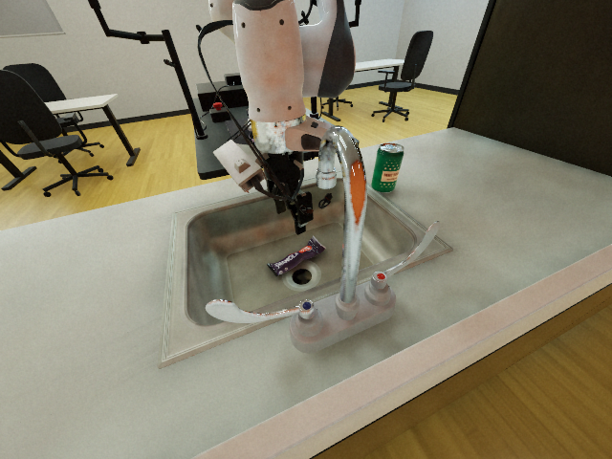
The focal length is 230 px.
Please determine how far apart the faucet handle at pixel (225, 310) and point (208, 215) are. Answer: ~36.7 cm
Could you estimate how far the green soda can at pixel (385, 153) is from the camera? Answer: ~48.6 cm
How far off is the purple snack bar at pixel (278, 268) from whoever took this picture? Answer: ~51.5 cm
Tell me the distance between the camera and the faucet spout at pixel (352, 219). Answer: ~18.5 cm
